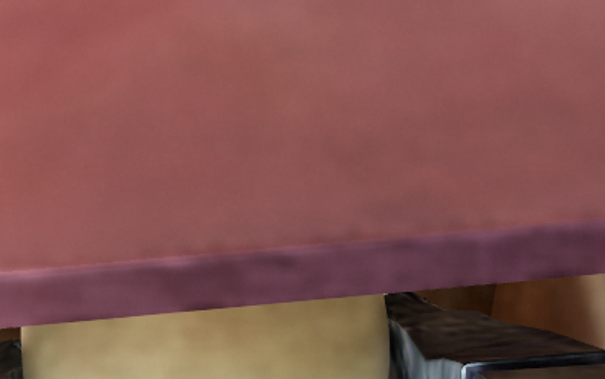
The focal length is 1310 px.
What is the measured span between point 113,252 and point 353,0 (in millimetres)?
33

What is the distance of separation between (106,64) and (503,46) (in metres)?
0.03

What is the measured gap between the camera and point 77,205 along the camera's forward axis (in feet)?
0.28

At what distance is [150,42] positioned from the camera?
0.327ft

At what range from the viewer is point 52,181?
88 mm

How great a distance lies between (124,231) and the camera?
0.08 metres

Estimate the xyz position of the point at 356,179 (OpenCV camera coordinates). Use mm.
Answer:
(4, -1, 88)

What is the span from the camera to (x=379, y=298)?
14.5 centimetres

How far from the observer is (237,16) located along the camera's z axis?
102 millimetres

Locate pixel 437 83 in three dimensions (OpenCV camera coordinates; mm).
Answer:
(10, -8, 96)

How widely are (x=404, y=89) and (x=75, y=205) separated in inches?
1.01

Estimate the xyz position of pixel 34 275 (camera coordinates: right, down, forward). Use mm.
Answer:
(-17, 5, 82)

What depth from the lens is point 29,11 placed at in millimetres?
103

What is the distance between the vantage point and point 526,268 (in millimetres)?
88

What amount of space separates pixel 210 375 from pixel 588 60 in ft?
0.16

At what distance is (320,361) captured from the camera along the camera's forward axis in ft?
0.42
